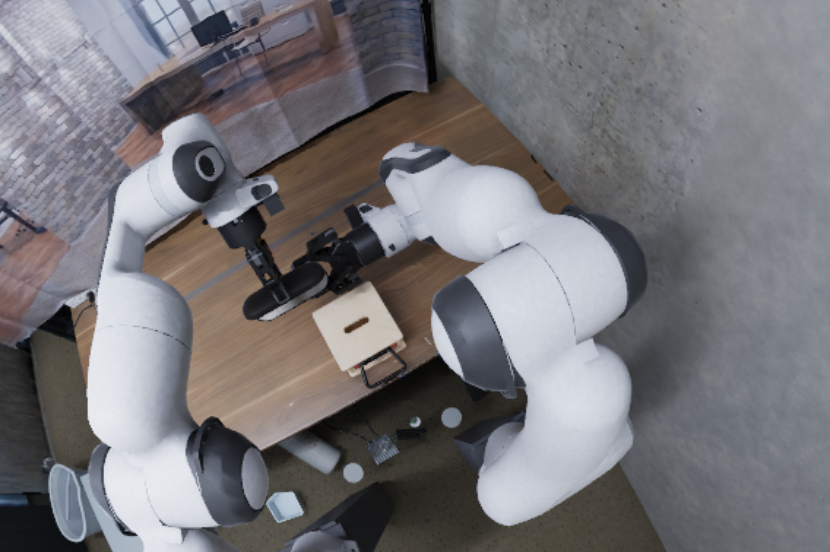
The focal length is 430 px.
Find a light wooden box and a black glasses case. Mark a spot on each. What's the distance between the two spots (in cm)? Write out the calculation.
Light wooden box: pixel (329, 317), depth ≈ 93.1 cm
Black glasses case: pixel (313, 275), depth ≈ 72.4 cm
Offset across the image ≈ 9.6 cm
Depth offset = 93.1 - 72.4 = 20.7 cm
Distance = sqrt(offset across the image^2 + depth offset^2) = sqrt(9.6^2 + 20.7^2) = 22.8 cm
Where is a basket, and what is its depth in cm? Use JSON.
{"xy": [75, 520], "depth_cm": 152.2}
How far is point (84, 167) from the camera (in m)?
0.83
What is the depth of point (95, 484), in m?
0.36
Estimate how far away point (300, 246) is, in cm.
113.3
